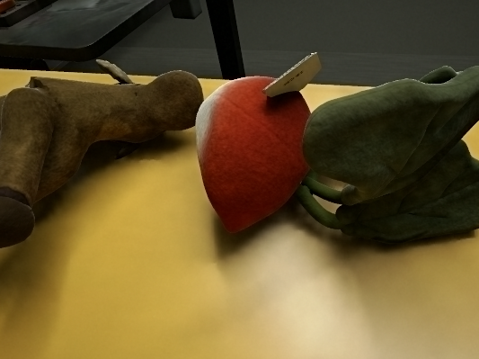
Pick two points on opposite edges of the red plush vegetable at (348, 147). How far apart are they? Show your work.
Physical size ≈ 13.0 cm
Edge pixels: (196, 141), (470, 152)
Size in pixels = √((470 − 196)² + (152 − 141)²) = 274 px
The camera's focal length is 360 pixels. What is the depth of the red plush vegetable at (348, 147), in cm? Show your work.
Depth = focal length × physical size / size in pixels = 360 × 13.0 / 274 = 17.1 cm
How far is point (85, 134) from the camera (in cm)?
22.7
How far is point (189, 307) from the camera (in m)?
0.19
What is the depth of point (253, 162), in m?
0.17
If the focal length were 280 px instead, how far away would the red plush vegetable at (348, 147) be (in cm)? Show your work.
Depth = focal length × physical size / size in pixels = 280 × 13.0 / 274 = 13.3 cm
